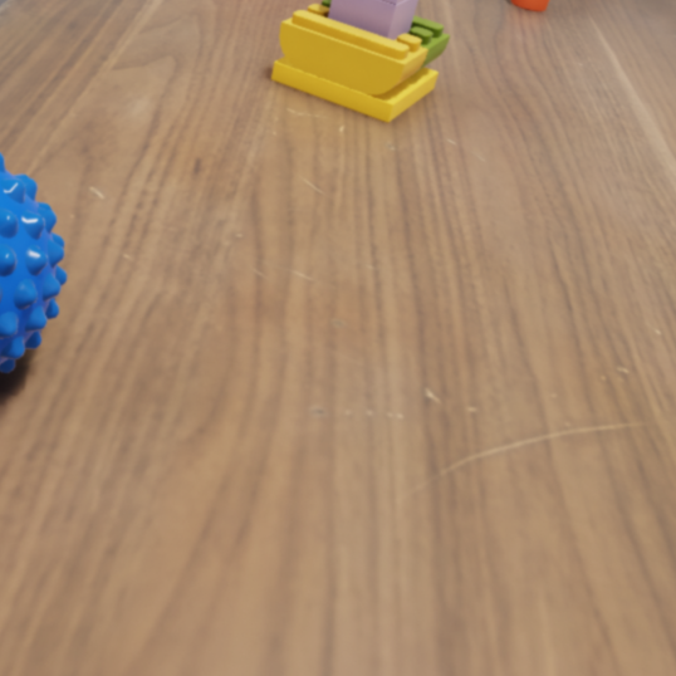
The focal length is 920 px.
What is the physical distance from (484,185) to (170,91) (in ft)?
0.49

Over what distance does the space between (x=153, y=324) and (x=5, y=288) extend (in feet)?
0.24

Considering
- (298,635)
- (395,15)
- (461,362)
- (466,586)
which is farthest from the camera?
(395,15)

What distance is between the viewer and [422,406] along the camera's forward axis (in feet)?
0.89

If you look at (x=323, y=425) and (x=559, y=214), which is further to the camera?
(x=559, y=214)

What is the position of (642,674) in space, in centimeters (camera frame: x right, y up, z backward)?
(6.7, -7.4, -21.3)

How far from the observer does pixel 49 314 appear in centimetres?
22.7

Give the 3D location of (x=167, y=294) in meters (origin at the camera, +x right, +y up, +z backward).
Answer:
(-0.054, 0.014, -0.287)

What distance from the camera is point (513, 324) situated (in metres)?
0.32

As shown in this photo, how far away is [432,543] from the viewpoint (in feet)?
0.75

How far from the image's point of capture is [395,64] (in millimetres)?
423

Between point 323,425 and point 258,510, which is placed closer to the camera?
point 258,510

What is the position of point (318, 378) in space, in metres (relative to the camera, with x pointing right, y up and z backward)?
(-0.006, -0.012, -0.271)

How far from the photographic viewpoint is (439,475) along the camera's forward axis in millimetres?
249

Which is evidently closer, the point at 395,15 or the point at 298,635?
the point at 298,635

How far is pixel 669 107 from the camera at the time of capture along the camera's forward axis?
54.5 cm

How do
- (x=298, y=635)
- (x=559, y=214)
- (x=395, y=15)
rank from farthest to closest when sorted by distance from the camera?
(x=395, y=15)
(x=559, y=214)
(x=298, y=635)

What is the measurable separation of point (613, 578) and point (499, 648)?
0.04 m

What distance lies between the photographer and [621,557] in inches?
9.49

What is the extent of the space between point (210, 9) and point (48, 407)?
0.36 metres

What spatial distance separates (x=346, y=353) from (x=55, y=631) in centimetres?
12.9

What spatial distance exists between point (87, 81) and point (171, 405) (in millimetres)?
221

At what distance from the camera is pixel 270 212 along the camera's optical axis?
0.34 m
